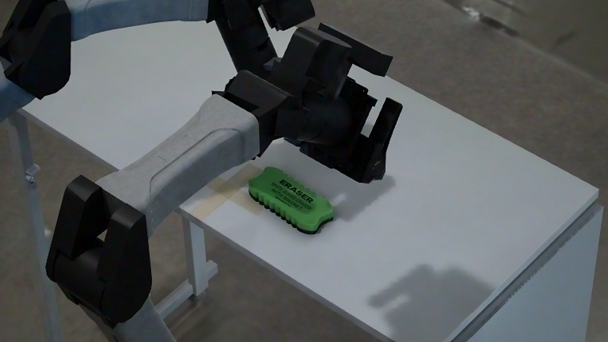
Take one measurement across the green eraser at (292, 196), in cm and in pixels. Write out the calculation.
True size: about 5.6 cm
Endpoints: (279, 216), (301, 184)
Apparent size = sqrt((301 - 279)^2 + (216 - 184)^2) = 39 px
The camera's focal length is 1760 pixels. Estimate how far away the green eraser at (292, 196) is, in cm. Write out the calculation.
Distance = focal length * true size / apparent size = 1760 * 5.6 / 39 = 252.7 cm
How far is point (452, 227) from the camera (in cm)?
237.5
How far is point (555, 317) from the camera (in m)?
2.49
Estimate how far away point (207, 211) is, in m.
2.41
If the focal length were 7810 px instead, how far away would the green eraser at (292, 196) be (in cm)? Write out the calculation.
Distance = focal length * true size / apparent size = 7810 * 5.6 / 39 = 1121.4 cm
